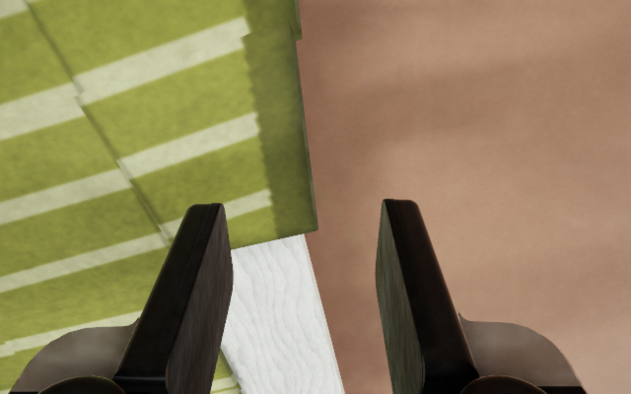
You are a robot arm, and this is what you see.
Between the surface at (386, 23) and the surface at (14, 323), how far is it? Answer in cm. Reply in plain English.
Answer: A string stretched from the surface at (14, 323) to the surface at (386, 23) would measure 21.4cm.
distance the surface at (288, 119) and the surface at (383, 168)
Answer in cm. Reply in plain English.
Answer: The segment joining the surface at (288, 119) and the surface at (383, 168) has a length of 15.0cm.
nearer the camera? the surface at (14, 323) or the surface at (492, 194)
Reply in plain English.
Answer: Of the surface at (14, 323) and the surface at (492, 194), the camera is closer to the surface at (14, 323).
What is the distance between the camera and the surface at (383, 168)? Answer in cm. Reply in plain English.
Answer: The surface at (383, 168) is at a depth of 27.3cm.
